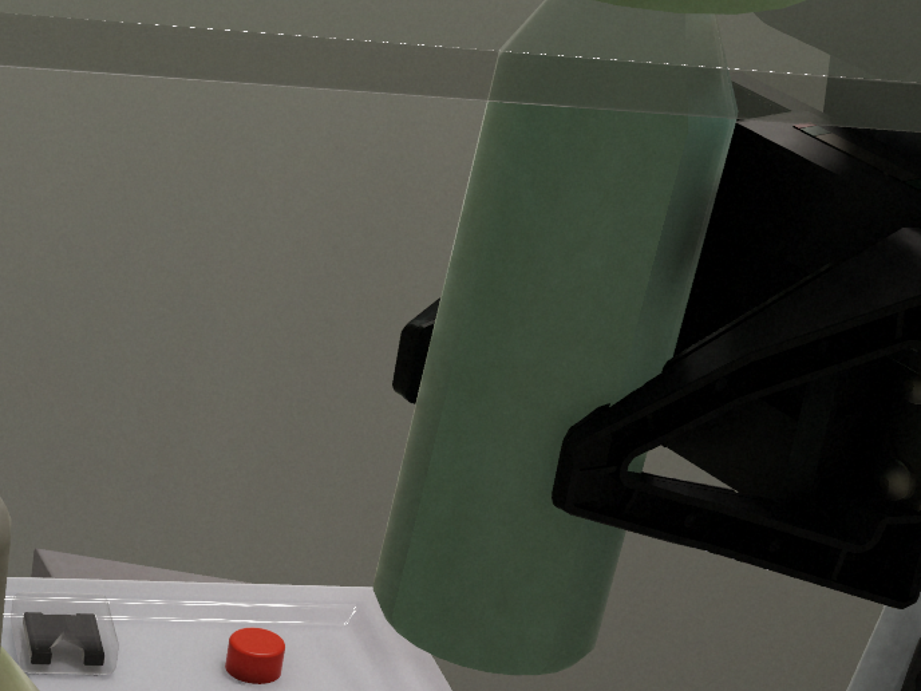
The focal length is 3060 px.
Can I get the width of the clear rectangular case at (62, 647)?
1: 0.05 metres
2: 0.02 metres
1
How far away does the clear rectangular case at (62, 647) sit from the point where this was shot?
1: 1.49 metres
2: 0.93 metres
1
